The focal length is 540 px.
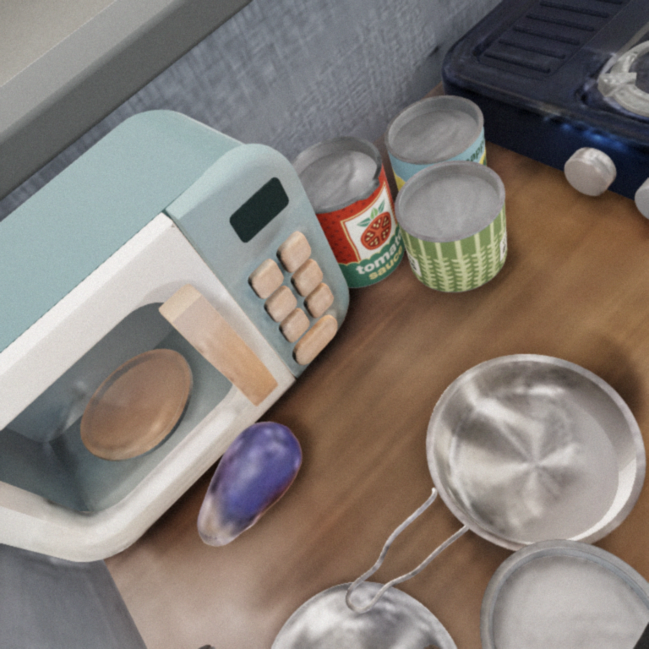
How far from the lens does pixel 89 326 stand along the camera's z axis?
22.3cm

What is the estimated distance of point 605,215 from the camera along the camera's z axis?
1.117 ft

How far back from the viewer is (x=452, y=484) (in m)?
0.279

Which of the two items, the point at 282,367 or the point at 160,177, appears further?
the point at 282,367

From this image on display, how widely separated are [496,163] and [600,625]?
0.982 feet

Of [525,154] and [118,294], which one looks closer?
[118,294]

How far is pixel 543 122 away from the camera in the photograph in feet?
1.144

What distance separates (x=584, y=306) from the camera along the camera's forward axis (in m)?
0.313

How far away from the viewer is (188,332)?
0.243 meters

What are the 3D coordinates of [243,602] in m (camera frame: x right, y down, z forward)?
(-0.042, 0.146, 0.284)

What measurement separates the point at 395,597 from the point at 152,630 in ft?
0.440

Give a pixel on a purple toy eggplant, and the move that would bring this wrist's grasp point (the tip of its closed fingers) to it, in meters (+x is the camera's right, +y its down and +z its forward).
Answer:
(277, 462), offset (-0.023, -0.017, 0.139)

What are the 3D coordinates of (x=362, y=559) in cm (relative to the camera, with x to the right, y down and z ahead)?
(1.9, 12.1, 27.8)

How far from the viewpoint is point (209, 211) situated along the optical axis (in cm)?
23.4

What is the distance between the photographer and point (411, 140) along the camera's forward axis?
1.203 feet

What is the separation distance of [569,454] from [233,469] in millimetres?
172

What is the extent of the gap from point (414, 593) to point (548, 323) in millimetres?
165

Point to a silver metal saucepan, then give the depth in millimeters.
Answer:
(568, 470), 269 millimeters

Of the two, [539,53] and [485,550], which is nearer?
[485,550]
